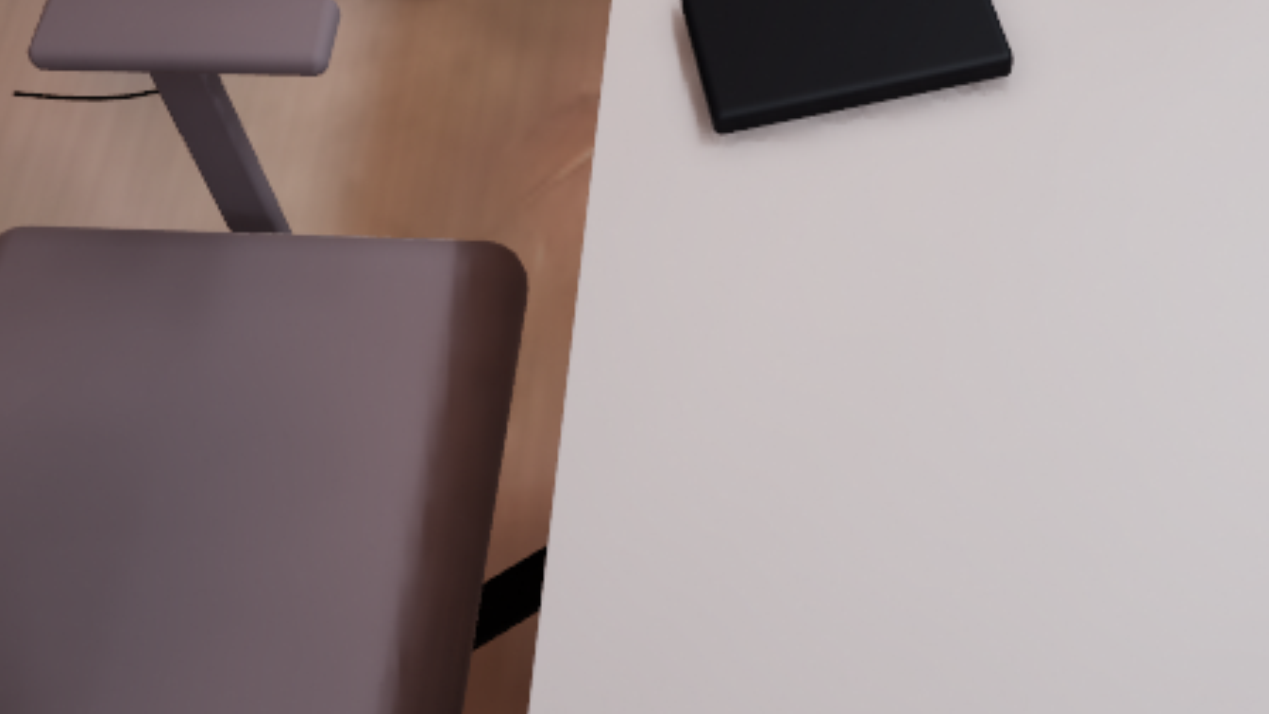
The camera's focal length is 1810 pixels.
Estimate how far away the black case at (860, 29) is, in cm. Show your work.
True size ≈ 21.1 cm
Edges: (696, 63), (993, 2)
Apparent size = sqrt((993 - 696)^2 + (63 - 2)^2) = 303 px
Depth = focal length * true size / apparent size = 1810 * 21.1 / 303 = 126.0 cm
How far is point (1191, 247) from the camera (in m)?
1.16
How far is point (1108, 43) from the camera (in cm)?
125.5
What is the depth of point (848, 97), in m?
1.22
